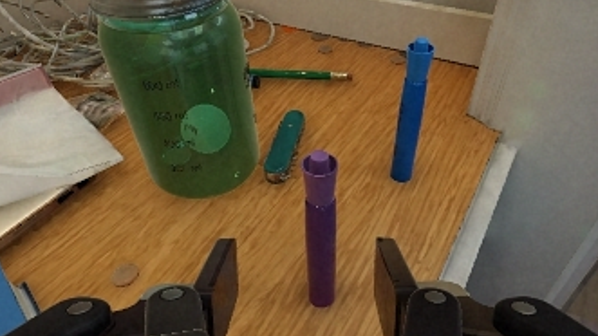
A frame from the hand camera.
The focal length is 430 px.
quick check: the teal pocket knife at <289, 132> left or right of the tool tip Answer: left
The gripper must shift which way to line up with the blue marker at <401, 161>, left or right? Answer: right
Along the approach direction, how far is the purple marker at <324, 232> past the fingertips? Answer: 0.073 m
What direction, left or right, puts the gripper in line with the green glass jar at <205, 125>? Answer: left
tcp to the teal pocket knife at <289, 132> along the approach axis, how far Answer: 0.250 m
Side offset from my fingertips to the purple marker at <324, 232>? Answer: right 0.009 m
What's the vertical misalignment between the gripper heading and the teal pocket knife at <289, 132>, seen in the wrist cam? Answer: up 0.009 m
The green glass jar at <205, 125> relative to the end effector axis, up/down, as seen from the wrist camera? Answer: up 0.027 m
